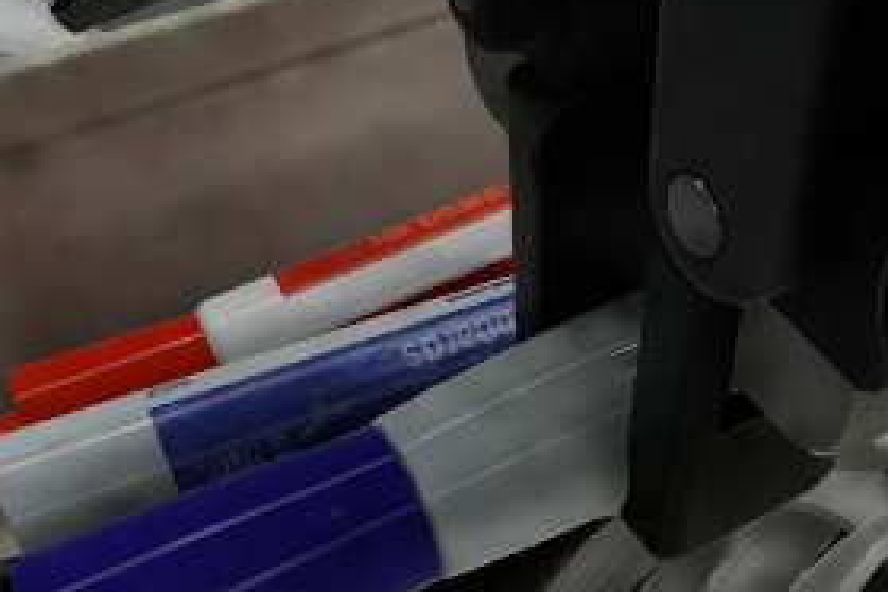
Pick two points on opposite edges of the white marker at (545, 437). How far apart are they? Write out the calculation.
Actual span ≈ 1.7 cm
Edge pixels: (504, 350), (585, 521)
Span in the image = √((585 - 504)² + (521 - 350)²) = 189 px
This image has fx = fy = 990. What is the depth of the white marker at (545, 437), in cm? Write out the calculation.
Distance = focal length · actual span / span in the image = 990 · 1.7 / 189 = 8.9 cm
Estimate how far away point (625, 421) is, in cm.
8.6
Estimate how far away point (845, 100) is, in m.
0.047
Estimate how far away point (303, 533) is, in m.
0.078
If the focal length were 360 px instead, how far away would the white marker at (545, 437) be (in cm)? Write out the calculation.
Distance = focal length · actual span / span in the image = 360 · 1.7 / 189 = 3.2 cm
